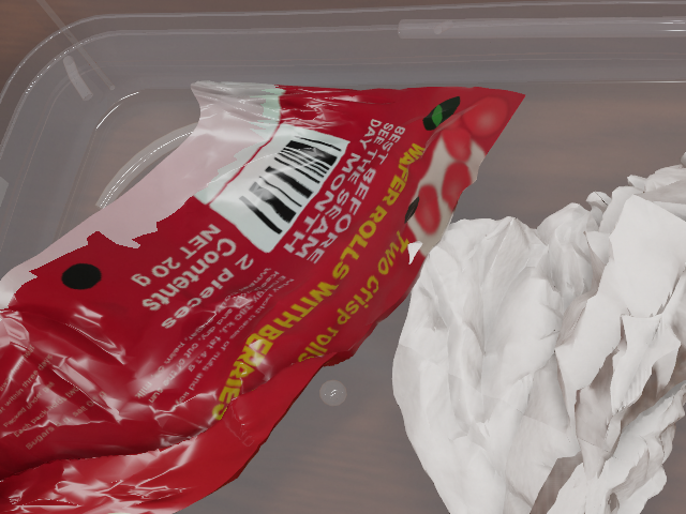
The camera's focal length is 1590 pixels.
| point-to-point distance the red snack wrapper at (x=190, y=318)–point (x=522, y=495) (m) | 0.081 |
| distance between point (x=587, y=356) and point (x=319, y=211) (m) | 0.080 |
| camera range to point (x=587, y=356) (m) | 0.296 |
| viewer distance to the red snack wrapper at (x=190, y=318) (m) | 0.338 |
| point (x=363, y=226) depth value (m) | 0.340 |
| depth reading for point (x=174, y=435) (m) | 0.330 |
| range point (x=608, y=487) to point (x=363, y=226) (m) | 0.081 |
